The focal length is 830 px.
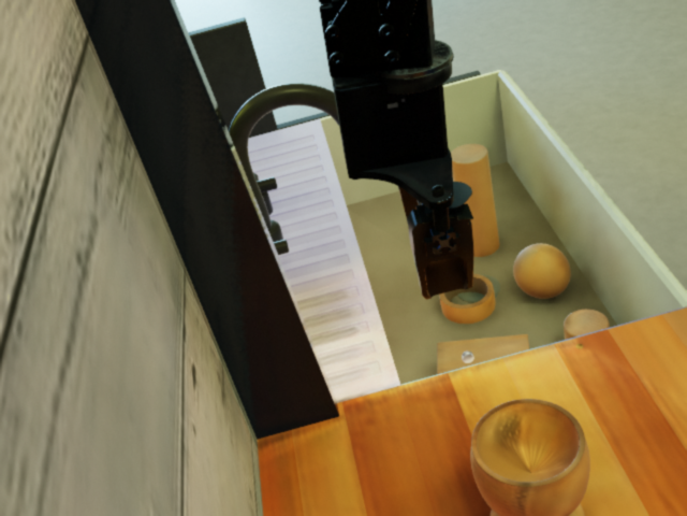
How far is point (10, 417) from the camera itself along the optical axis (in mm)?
159

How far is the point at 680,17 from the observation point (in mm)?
1949

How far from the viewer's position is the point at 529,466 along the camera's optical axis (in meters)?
0.35

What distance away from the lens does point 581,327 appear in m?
0.55

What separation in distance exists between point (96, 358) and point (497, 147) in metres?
0.60

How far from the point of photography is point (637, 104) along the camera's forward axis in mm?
1680

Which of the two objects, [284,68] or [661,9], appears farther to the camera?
[284,68]

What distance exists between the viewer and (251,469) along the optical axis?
40.6 cm

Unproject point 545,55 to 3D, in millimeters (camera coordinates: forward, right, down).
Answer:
(1943, 472, -472)

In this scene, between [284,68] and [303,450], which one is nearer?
[303,450]

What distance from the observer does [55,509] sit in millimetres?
169

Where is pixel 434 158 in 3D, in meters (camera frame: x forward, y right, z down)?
(0.382, 0.042, -0.046)

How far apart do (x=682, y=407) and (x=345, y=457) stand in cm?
16.6

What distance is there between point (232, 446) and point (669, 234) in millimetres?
1132

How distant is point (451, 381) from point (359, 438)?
2.34 inches

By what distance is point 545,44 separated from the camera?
6.522 ft
